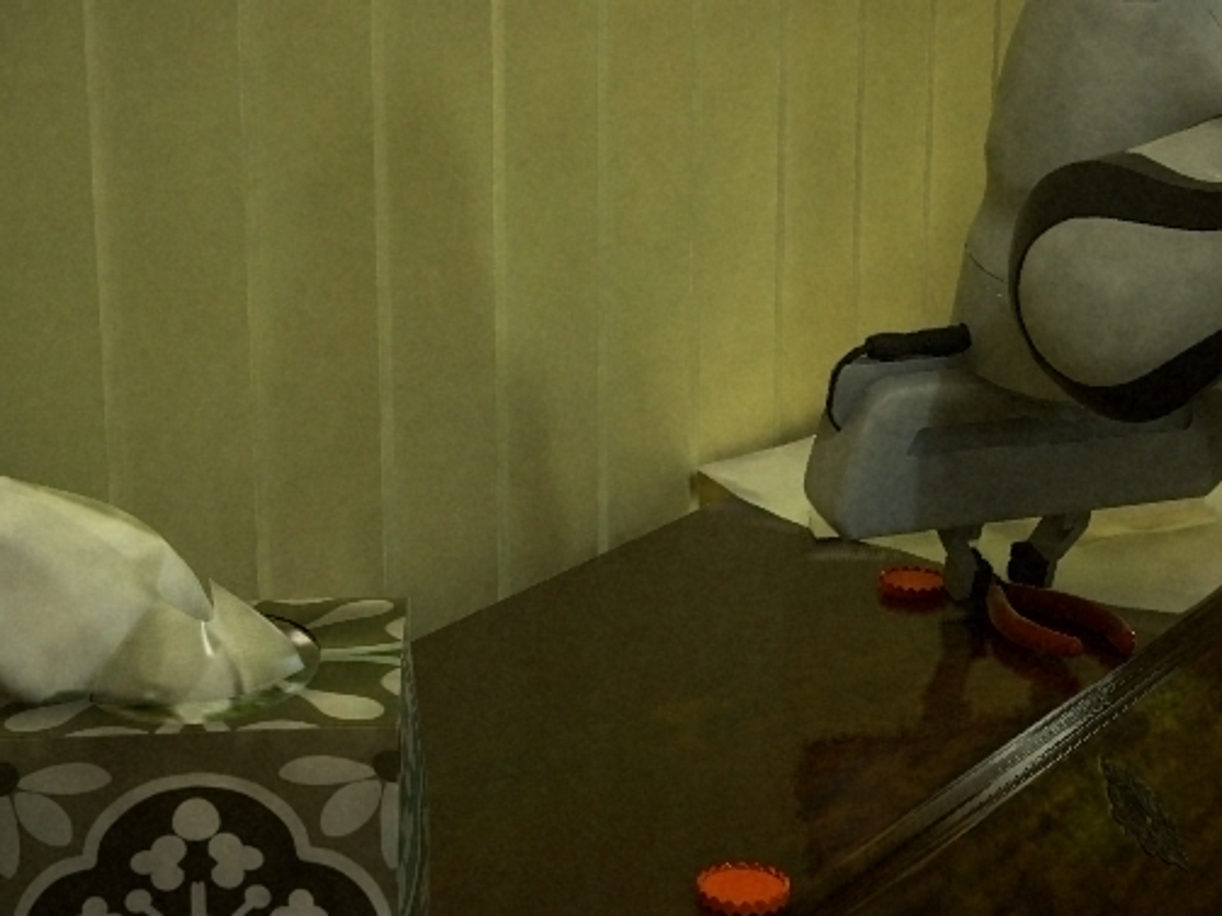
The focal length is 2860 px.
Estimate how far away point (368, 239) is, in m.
1.192
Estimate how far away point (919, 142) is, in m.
1.617
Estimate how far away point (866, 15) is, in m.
1.538
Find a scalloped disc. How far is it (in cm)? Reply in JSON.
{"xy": [727, 880], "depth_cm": 99.2}
